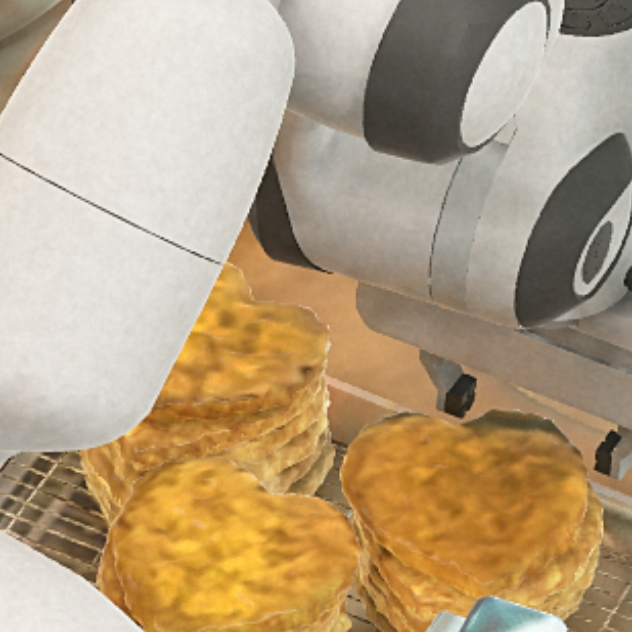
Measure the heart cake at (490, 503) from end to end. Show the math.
Physical size ~ 12.2 cm
Edge pixels: (351, 507), (586, 501)
Size in the image = sqrt((586 - 351)**2 + (507 - 501)**2) = 235 px
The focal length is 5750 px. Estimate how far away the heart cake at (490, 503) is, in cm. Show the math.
Depth = focal length * physical size / size in the image = 5750 * 12.2 / 235 = 298.5 cm
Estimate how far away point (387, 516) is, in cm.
296.5
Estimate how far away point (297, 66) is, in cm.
239.0
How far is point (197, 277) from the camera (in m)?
2.344
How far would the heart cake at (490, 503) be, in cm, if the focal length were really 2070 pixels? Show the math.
Depth = focal length * physical size / size in the image = 2070 * 12.2 / 235 = 107.5 cm
